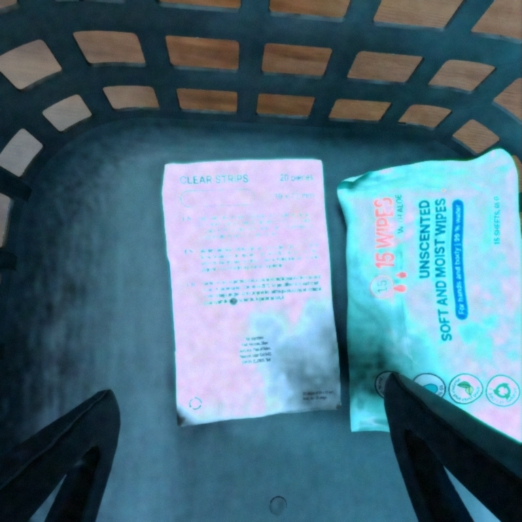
hand lateral shift for pixel (299, 192) - 2 cm right
in-plane offset from the gripper axis to pixel (334, 403) - 3 cm right, 2 cm down
left or right from the jaws to pixel (216, 499) - left
